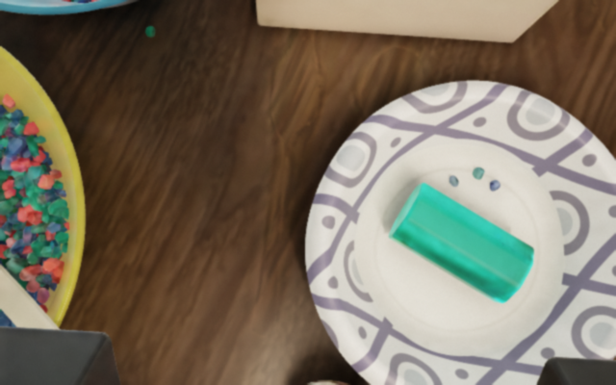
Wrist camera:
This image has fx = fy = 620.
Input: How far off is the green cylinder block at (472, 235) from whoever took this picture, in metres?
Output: Somewhere near 0.275 metres.
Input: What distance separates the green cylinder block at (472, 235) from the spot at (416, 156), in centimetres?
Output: Straight line: 5.0 centimetres.
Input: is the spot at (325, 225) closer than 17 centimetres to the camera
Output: No.
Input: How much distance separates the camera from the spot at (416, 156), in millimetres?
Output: 302 millimetres.
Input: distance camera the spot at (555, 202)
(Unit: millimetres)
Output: The spot at (555, 202) sits about 300 millimetres away.
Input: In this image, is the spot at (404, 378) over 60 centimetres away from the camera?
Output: No.
